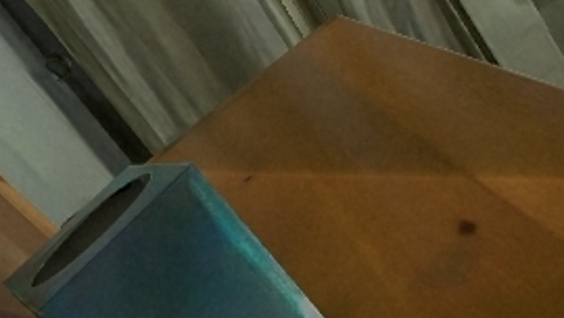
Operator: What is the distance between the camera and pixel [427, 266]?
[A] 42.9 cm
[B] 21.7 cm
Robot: A
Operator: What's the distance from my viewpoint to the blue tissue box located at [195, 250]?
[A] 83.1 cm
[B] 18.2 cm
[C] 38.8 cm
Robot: C
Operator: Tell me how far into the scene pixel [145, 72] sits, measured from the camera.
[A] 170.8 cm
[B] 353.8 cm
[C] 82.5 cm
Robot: A
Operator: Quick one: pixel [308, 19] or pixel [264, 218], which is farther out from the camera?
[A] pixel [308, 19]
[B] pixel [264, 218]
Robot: A
